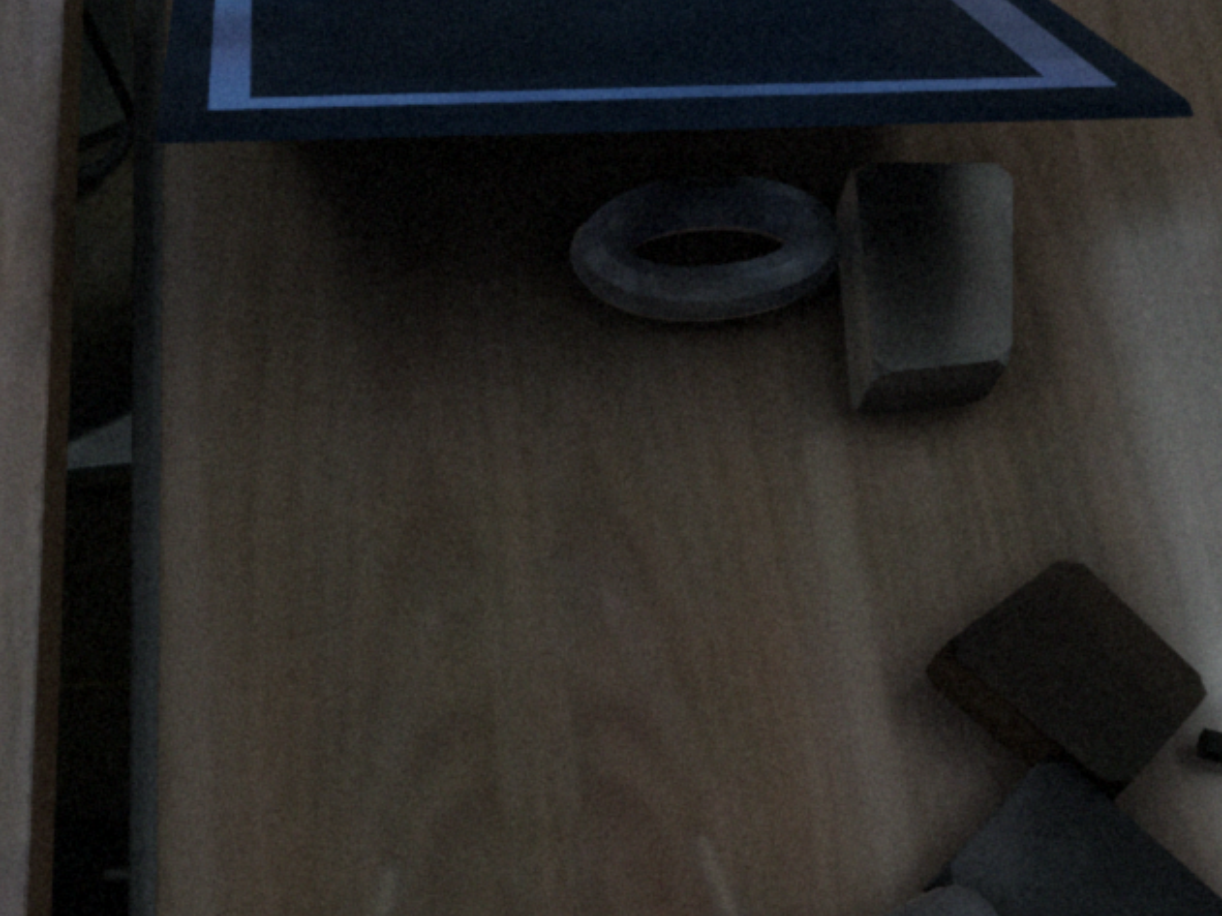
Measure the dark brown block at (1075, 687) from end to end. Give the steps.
Real span ≈ 5.5 cm
Opposite edges: (991, 609), (1152, 758)
Span in pixels = sqrt((1152 - 991)^2 + (758 - 609)^2) = 219 px
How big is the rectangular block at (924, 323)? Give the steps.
Real span ≈ 7.5 cm
Opposite edges: (924, 163), (924, 410)
Span in pixels = 410 - 163 = 247 px
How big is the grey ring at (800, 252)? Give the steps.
Real span ≈ 8.3 cm
Opposite edges: (571, 248), (842, 248)
Span in pixels = 842 - 571 = 271 px
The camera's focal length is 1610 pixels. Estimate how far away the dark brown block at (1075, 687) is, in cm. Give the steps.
Distance from the camera = focal length * real span / span in pixels = 1610 * 5.5 / 219 = 40.4 cm
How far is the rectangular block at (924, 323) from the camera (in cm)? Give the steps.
Distance from the camera = focal length * real span / span in pixels = 1610 * 7.5 / 247 = 48.9 cm
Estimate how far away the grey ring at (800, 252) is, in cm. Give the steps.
Distance from the camera = focal length * real span / span in pixels = 1610 * 8.3 / 271 = 49.3 cm
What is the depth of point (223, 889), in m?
0.42
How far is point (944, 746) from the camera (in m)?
0.44
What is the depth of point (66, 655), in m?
1.30
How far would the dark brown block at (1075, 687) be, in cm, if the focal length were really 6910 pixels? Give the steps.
Distance from the camera = focal length * real span / span in pixels = 6910 * 5.5 / 219 = 173.5 cm
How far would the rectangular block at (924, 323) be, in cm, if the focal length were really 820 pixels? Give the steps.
Distance from the camera = focal length * real span / span in pixels = 820 * 7.5 / 247 = 24.9 cm
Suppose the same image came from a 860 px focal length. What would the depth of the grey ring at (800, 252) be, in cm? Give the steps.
Distance from the camera = focal length * real span / span in pixels = 860 * 8.3 / 271 = 26.3 cm
